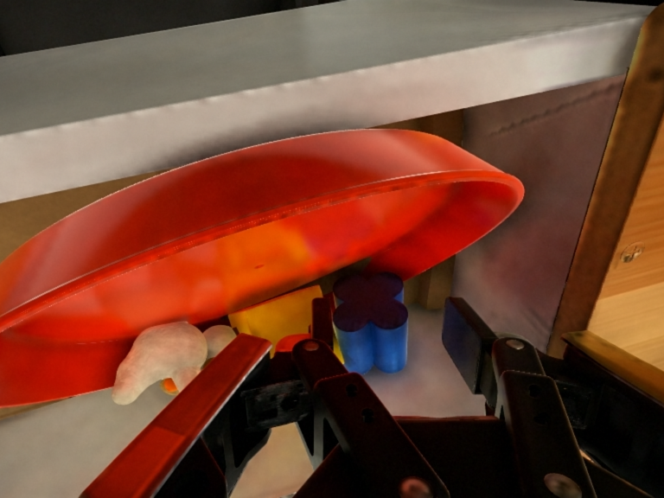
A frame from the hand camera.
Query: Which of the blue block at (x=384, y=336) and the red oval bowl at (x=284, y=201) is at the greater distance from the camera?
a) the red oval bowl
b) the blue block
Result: b) the blue block
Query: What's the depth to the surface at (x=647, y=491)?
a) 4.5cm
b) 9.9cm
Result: b) 9.9cm
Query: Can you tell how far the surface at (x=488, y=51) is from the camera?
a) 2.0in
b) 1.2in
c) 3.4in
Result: c) 3.4in
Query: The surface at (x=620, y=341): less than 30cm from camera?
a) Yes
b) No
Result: a) Yes
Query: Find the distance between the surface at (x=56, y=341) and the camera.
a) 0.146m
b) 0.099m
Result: a) 0.146m
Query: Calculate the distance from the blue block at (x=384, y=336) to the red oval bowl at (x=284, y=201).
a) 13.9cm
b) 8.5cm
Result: a) 13.9cm
